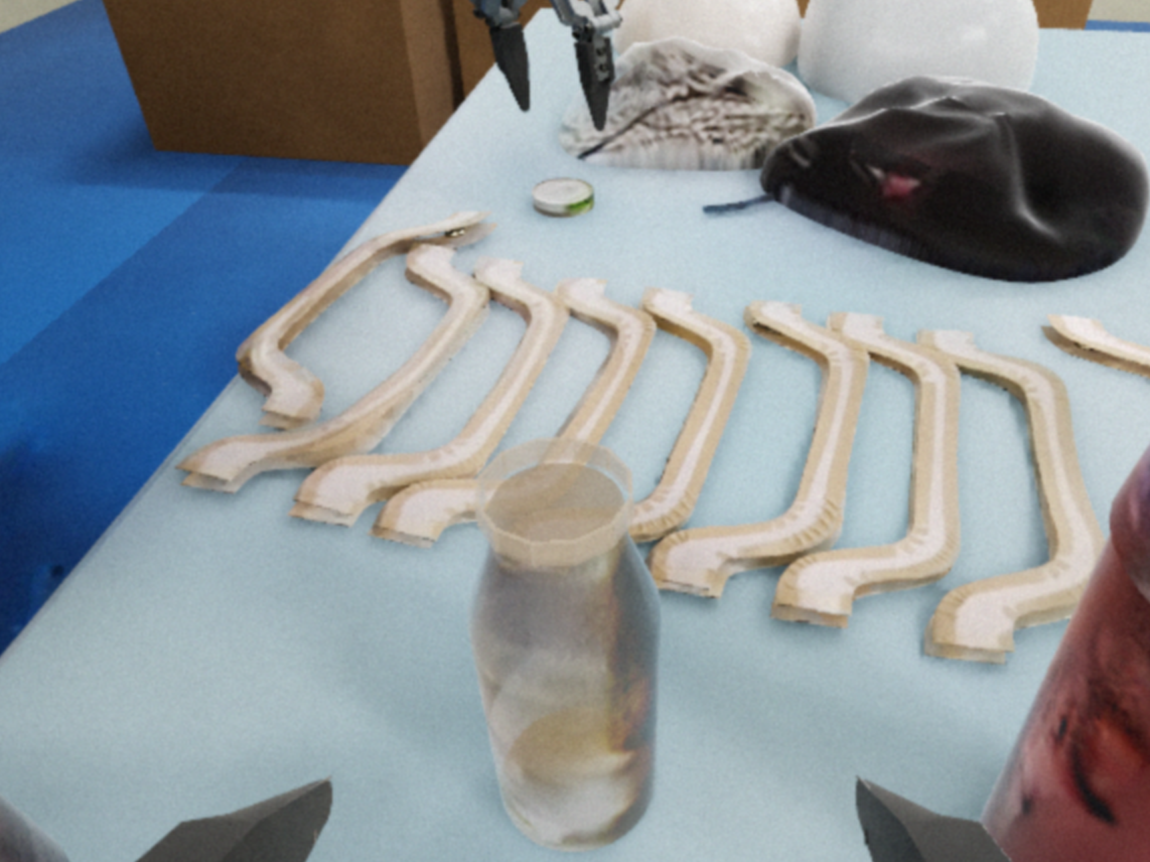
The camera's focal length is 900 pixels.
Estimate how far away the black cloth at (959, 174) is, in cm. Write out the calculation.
Physical span ≈ 28.4 cm
Edge pixels: (795, 135), (1145, 218)
Span in the image = √((1145 - 795)² + (218 - 135)²) = 360 px
Depth = focal length × physical span / span in the image = 900 × 28.4 / 360 = 71.0 cm
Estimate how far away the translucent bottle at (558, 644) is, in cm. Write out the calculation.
Physical span ≈ 6.1 cm
Edge pixels: (471, 644), (660, 644)
Span in the image = 660 - 471 = 189 px
Depth = focal length × physical span / span in the image = 900 × 6.1 / 189 = 29.0 cm
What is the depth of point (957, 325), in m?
0.625
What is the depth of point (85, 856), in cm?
33.9
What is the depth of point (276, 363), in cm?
56.6
